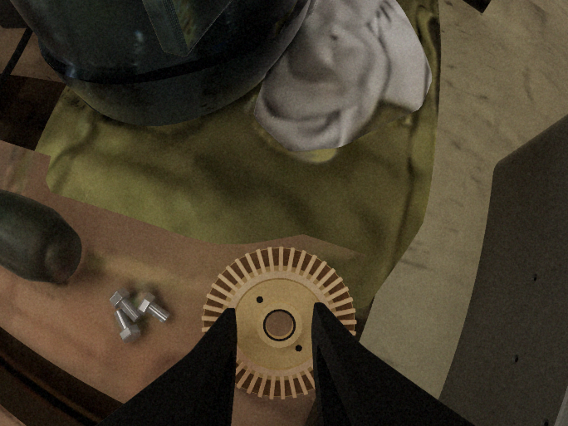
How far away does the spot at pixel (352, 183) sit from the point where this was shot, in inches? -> The depth is 5.5 in.
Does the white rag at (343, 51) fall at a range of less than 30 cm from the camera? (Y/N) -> Y
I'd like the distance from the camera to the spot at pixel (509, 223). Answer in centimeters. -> Roughly 32.3 cm from the viewpoint.
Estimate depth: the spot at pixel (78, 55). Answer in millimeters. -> Roughly 95 mm.
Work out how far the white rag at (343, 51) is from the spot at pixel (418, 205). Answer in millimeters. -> 76 mm
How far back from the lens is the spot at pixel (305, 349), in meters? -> It's about 0.118 m away.
